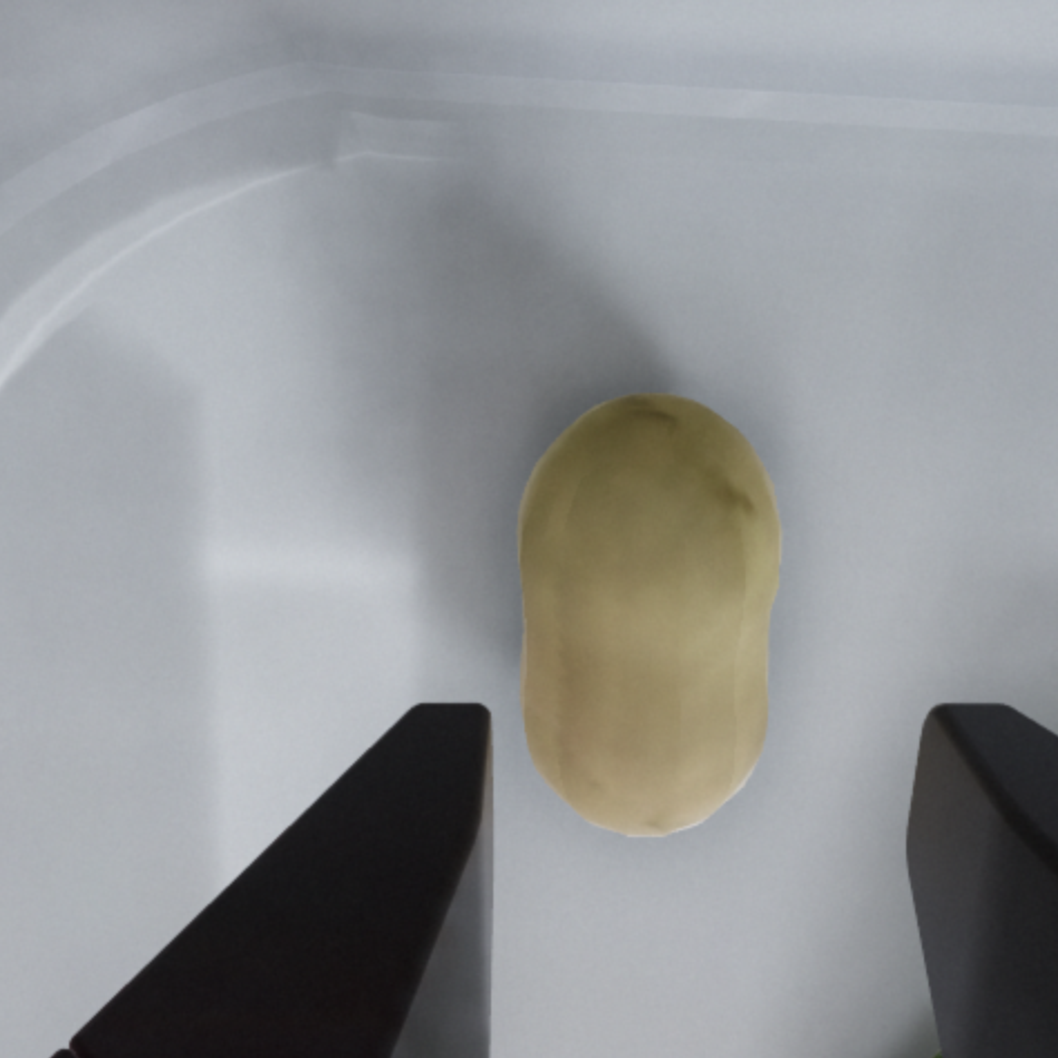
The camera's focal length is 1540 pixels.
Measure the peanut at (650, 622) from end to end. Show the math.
True span ≈ 2.9 cm
Endpoints: (650, 393), (650, 836)
Apparent span = 836 - 393 = 443 px
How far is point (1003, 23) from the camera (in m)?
0.079
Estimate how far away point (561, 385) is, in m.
0.102
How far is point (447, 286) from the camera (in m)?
0.099
